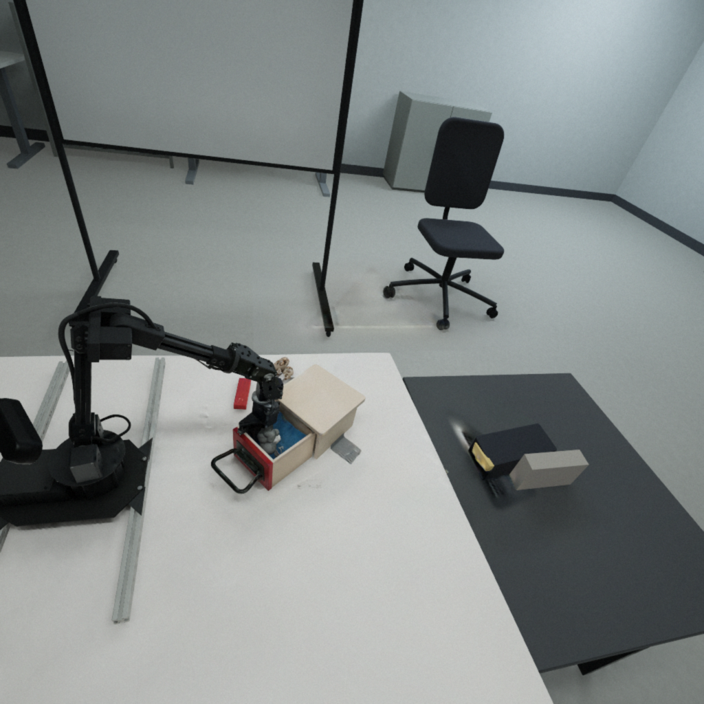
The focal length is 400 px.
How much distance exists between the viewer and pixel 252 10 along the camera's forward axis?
1.649 m

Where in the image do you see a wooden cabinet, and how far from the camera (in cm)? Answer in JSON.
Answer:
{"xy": [327, 408], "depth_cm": 86.3}

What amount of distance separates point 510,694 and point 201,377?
0.870 m

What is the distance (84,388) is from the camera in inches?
23.85

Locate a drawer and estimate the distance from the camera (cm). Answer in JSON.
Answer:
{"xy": [251, 458], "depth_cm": 79.1}

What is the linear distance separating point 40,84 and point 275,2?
1038 millimetres

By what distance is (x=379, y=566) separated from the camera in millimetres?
734

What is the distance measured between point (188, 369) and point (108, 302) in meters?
0.464

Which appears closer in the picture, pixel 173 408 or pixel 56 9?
pixel 173 408

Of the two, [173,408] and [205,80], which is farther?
[205,80]

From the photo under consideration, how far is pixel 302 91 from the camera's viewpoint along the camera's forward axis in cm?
186.2

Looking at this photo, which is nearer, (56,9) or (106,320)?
(106,320)

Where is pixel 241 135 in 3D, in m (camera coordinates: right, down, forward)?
(-0.531, -1.045, 1.939)

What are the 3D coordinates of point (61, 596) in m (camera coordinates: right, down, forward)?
(-0.450, 0.379, 0.624)

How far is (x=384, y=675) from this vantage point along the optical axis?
61.4cm

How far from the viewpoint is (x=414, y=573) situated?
0.735 metres

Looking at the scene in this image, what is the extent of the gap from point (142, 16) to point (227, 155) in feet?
1.892

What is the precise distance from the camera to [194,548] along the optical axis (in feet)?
2.316

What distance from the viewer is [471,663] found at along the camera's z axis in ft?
2.110
